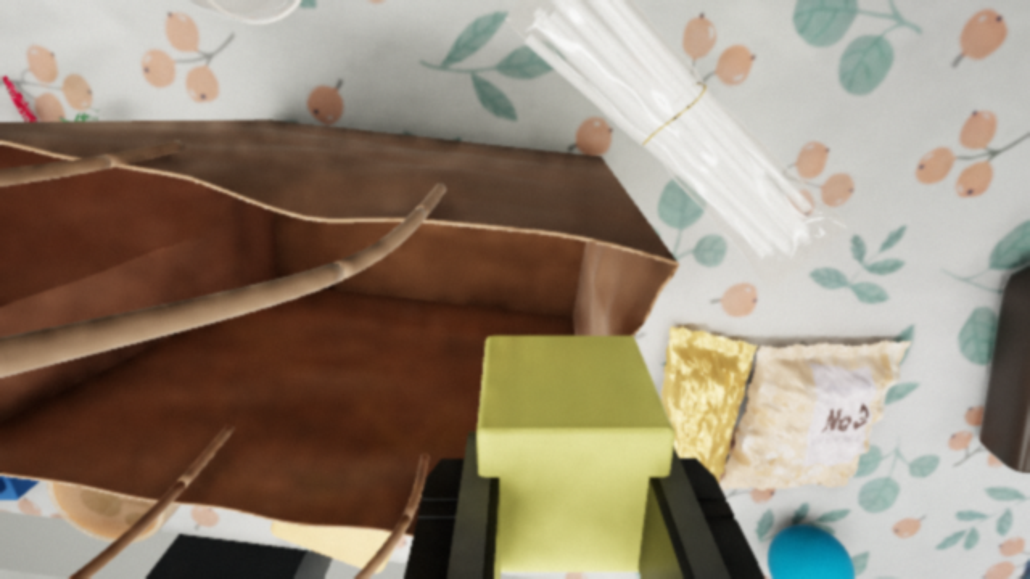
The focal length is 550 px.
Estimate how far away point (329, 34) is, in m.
0.324
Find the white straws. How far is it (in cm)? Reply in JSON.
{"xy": [657, 116], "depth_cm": 31.2}
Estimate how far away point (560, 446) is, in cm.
9.2
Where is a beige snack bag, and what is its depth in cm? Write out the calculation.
Position in the image: (839, 383)
Edge pixels: (748, 396), (870, 431)
Span in the image = √((870 - 748)² + (431 - 396)²) = 127 px
Physical span ≈ 8.6 cm
Depth = focal length · physical span / span in the image = 550 · 8.6 / 127 = 37.2 cm
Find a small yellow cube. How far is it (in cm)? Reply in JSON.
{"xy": [583, 489], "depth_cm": 9.6}
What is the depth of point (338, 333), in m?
0.312
